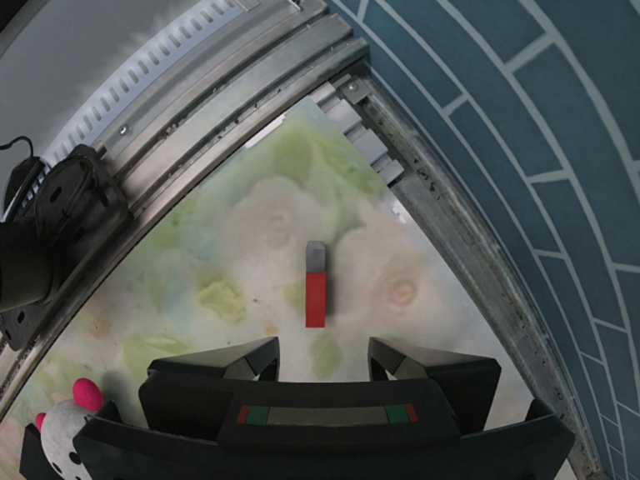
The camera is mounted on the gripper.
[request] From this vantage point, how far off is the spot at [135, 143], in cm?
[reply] The spot at [135, 143] has a depth from the camera of 20 cm.
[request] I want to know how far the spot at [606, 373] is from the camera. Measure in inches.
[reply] Along the camera's viewing axis, the spot at [606, 373] is 7 in out.
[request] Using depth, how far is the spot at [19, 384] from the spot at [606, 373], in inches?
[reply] The Euclidean distance from the spot at [19, 384] to the spot at [606, 373] measures 23 in.
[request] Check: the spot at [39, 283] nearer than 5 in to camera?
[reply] No
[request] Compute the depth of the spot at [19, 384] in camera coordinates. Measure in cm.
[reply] From the lens, the spot at [19, 384] is about 21 cm away.
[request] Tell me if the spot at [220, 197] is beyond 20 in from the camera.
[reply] No
